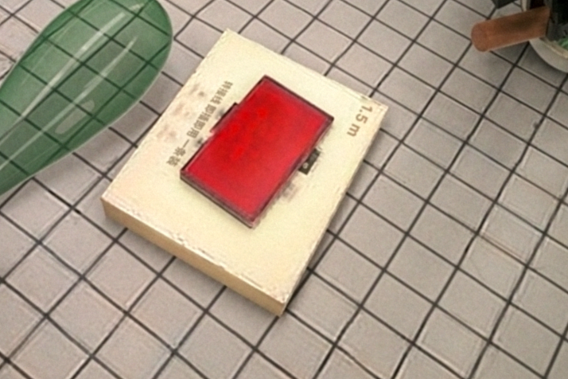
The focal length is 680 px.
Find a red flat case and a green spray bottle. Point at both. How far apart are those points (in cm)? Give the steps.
Red flat case: at (262, 130), depth ≈ 56.1 cm
Green spray bottle: at (92, 72), depth ≈ 53.5 cm
Difference across the image ≈ 14.3 cm
Depth difference = 56.1 - 53.5 = 2.6 cm
Distance = √(difference across the image² + depth difference²) = √(14.3² + 2.6²) = 14.5 cm
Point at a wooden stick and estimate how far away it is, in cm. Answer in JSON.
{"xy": [528, 30], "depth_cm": 60.6}
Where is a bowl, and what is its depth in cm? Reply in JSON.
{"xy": [565, 63], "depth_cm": 63.7}
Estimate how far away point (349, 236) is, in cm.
57.0
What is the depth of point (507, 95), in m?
0.658
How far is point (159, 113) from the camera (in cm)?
62.2
